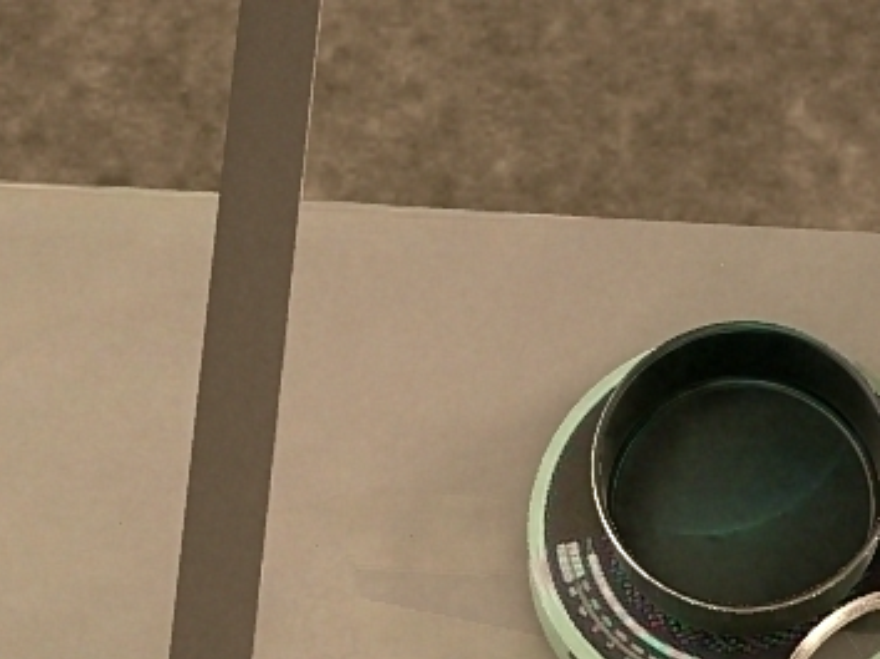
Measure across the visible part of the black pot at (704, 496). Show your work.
Real size ≈ 20.0 cm
Edges: (735, 321), (735, 635)
Size in pixels = 635 - 321 = 314 px
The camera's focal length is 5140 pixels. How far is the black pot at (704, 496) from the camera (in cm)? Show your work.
Distance from the camera = focal length × real size / size in pixels = 5140 × 20.0 / 314 = 327.4 cm
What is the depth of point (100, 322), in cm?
347.4
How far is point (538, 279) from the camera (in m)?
3.454
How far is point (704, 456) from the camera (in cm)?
332.7
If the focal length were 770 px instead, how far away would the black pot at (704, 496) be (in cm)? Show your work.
Distance from the camera = focal length × real size / size in pixels = 770 × 20.0 / 314 = 49.0 cm
